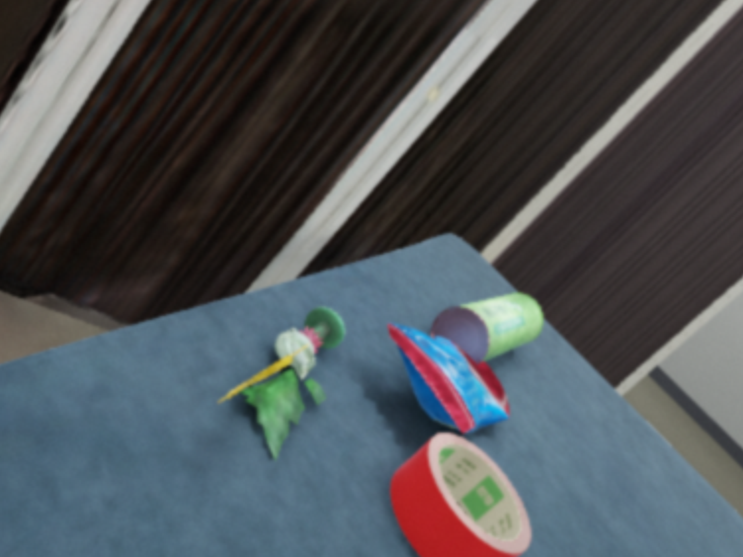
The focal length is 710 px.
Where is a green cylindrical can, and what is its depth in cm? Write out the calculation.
Position in the image: (495, 322)
Endpoints: (480, 300), (492, 357)
Span in the image = √((492 − 480)² + (357 − 300)²) = 58 px
Actual span ≈ 6.5 cm
Depth = focal length × actual span / span in the image = 710 × 6.5 / 58 = 79.6 cm
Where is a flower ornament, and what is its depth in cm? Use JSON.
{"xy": [275, 403], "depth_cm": 50.4}
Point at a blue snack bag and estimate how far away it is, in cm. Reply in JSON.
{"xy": [427, 364], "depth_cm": 59.5}
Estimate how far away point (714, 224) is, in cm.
154.7
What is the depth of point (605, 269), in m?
1.597
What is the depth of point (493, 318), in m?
0.762
